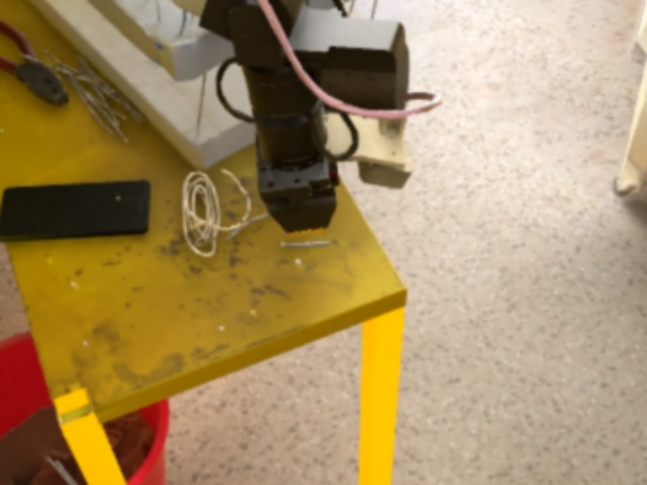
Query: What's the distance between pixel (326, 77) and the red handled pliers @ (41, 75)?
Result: 47.2 cm
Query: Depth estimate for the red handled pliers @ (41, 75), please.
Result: 111.5 cm
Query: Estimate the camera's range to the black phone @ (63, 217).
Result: 98.3 cm
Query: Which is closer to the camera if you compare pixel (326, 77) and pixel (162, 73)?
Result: Pixel (326, 77)
